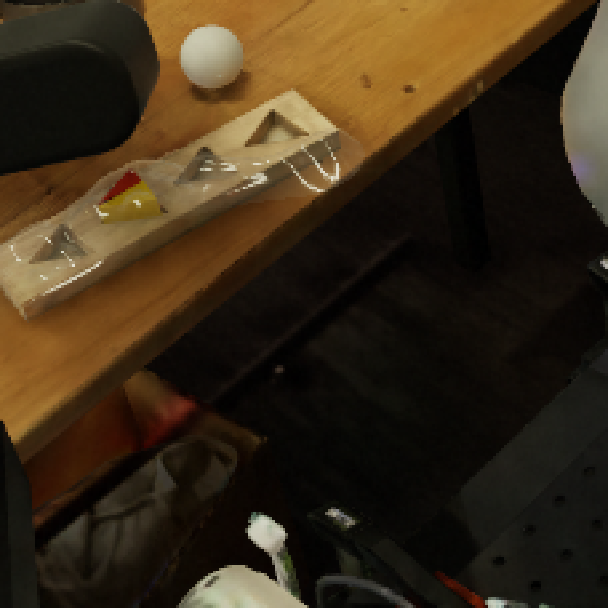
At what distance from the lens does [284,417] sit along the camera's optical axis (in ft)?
6.63

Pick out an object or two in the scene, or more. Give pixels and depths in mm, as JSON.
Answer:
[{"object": "white ball", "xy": [217, 68], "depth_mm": 1083}, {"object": "wooden board", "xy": [297, 137], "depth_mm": 1055}]

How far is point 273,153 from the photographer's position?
1.03 metres

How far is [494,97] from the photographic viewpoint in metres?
2.35

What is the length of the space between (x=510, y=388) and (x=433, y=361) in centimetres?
10.0

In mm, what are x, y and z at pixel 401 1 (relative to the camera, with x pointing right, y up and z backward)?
(64, 198, -1140)

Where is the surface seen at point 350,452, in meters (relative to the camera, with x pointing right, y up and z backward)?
(0.051, -0.163, -1.970)

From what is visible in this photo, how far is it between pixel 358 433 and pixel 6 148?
1577 mm

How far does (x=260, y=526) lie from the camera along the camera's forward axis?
74.3 centimetres

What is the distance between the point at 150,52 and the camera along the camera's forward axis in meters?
0.44

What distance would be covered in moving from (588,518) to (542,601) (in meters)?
0.06

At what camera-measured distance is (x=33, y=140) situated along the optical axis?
42.4cm

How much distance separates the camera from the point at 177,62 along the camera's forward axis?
1.14 m

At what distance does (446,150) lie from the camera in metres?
2.00
